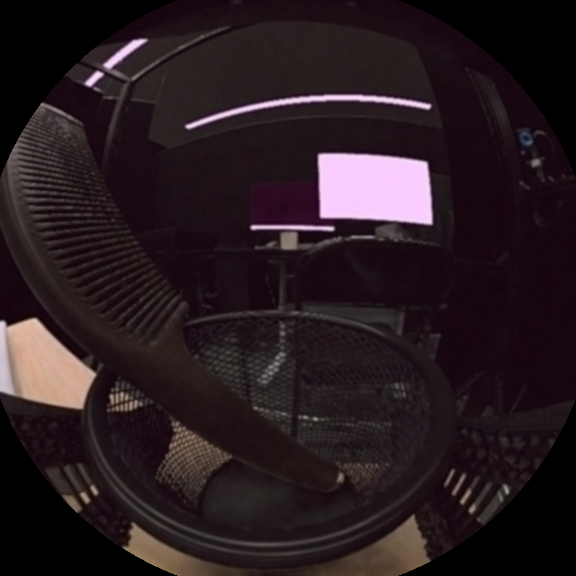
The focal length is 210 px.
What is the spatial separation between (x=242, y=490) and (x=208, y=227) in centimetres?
197.7

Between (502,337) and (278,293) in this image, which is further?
(278,293)

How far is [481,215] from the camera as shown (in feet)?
1.912

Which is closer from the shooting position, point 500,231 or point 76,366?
point 76,366

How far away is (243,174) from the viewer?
1657 mm

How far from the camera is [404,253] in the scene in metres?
0.432

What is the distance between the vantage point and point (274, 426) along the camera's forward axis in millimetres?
61

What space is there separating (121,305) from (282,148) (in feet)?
6.303

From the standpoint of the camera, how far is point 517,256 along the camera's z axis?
0.429 m

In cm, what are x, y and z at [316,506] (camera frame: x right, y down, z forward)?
(1.5, 11.2, 6.7)

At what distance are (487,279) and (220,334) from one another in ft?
6.292

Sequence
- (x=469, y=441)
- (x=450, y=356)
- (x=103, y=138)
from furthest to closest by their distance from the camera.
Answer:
(x=103, y=138)
(x=450, y=356)
(x=469, y=441)

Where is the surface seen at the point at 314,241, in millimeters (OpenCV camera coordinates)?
(208, -362, 1627)

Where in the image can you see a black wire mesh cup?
(258,516)

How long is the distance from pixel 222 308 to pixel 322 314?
1.880 meters

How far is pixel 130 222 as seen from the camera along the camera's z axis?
3.900ft

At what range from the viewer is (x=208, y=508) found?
6.1 cm

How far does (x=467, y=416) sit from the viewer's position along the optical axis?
587mm

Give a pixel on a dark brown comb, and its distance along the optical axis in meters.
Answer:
(73, 239), 0.031 meters
